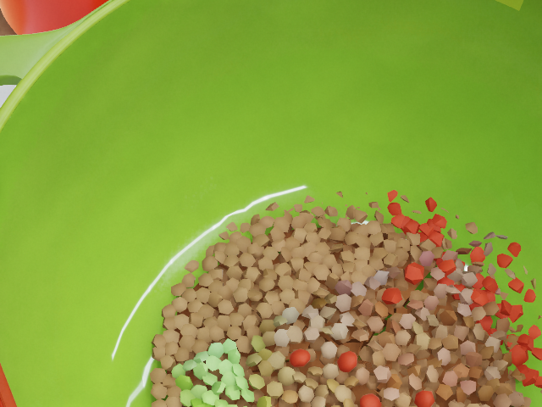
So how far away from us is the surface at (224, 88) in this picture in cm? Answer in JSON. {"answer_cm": 36}
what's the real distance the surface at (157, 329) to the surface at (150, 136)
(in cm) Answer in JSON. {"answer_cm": 5}
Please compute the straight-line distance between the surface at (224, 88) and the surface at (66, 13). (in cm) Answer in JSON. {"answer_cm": 5}
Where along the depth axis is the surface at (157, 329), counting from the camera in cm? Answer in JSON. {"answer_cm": 36}
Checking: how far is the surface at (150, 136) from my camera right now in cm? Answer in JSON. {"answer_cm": 35}
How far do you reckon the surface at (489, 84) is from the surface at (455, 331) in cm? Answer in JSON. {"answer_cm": 7}
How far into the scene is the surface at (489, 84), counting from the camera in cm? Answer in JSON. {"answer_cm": 35}
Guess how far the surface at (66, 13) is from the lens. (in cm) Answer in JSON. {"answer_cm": 37}
